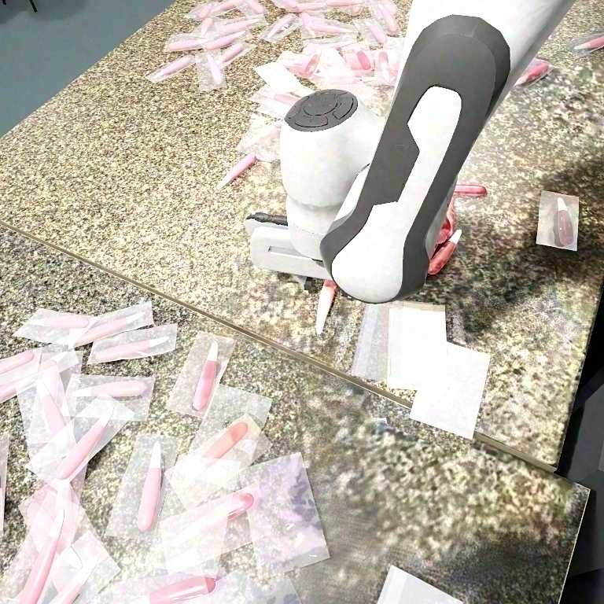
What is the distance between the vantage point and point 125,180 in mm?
890

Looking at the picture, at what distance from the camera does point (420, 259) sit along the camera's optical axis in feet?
1.35

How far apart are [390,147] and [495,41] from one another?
0.09m

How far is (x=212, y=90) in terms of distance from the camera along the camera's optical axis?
3.378 ft

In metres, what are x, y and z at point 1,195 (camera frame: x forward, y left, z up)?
(0.889, 0.537, 0.191)

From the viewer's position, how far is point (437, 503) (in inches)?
21.76

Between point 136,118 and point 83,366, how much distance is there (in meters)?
0.55

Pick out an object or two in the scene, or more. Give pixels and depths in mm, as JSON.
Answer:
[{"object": "plastic bag", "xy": [420, 351], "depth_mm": 645}]

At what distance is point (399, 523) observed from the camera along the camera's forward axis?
0.54 metres

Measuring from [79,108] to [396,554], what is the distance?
100.5cm

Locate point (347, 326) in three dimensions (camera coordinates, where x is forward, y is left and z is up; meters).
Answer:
(0.690, -0.063, -0.034)

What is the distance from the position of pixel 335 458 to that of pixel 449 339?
0.22 metres

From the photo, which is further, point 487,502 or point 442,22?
point 487,502

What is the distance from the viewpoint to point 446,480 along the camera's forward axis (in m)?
0.57

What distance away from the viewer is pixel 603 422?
23.91 inches

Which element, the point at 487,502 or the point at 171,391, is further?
the point at 171,391

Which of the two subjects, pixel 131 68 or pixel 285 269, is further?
pixel 131 68

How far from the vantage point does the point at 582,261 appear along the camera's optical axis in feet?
2.38
